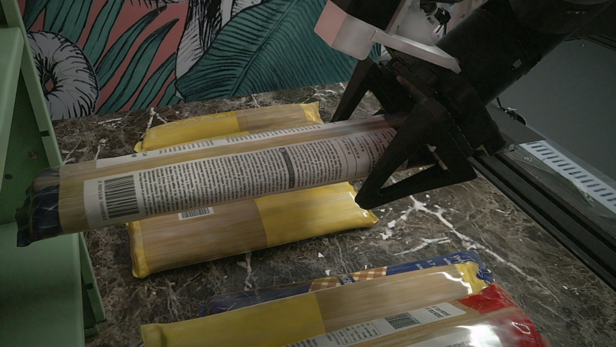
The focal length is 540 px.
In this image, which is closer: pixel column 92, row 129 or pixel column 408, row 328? Pixel column 408, row 328.
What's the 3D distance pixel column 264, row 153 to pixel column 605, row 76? 88.7 centimeters.
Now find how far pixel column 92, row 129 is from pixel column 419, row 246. 55.2 centimeters.
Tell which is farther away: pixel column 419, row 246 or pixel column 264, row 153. Pixel column 419, row 246.
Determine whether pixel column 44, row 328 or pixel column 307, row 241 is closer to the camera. Pixel column 44, row 328.
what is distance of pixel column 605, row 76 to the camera 99.3 centimeters.
